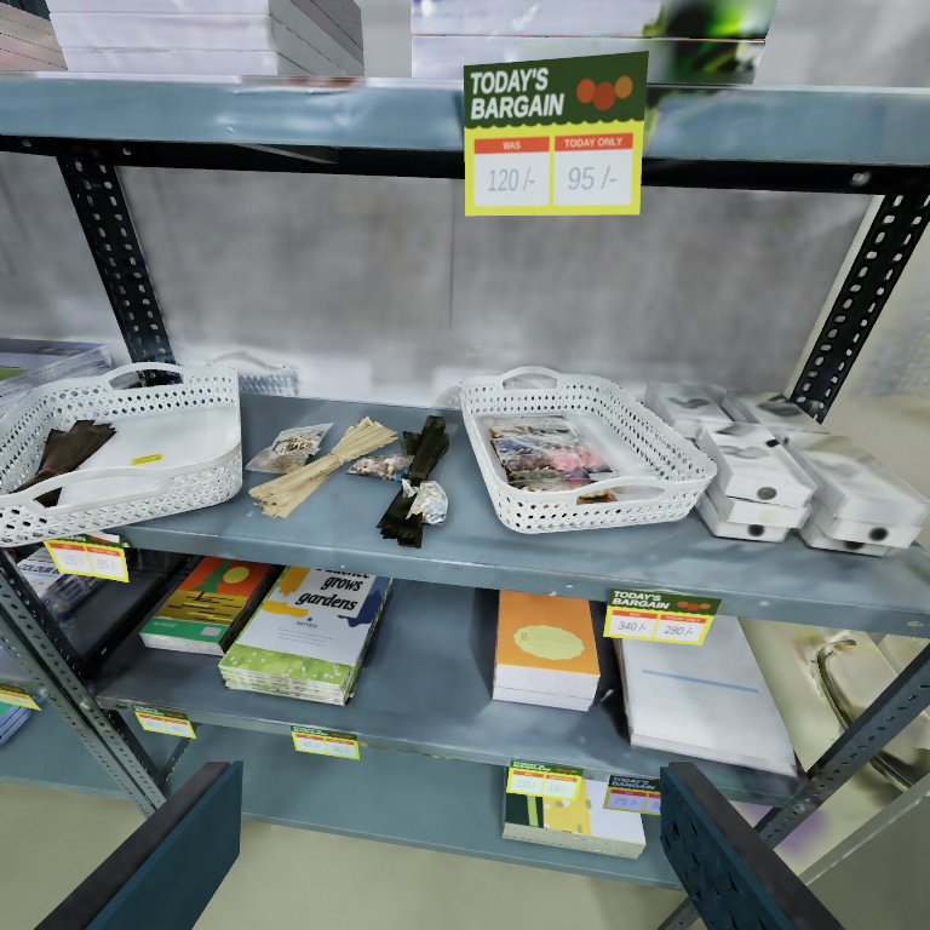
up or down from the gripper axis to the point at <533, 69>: up
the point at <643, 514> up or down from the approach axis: up
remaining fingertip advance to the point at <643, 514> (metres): 0.378
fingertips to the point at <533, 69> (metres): 0.330
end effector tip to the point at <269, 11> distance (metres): 0.406
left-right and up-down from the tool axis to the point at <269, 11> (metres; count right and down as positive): -0.115, -0.366
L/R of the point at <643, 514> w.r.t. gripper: right
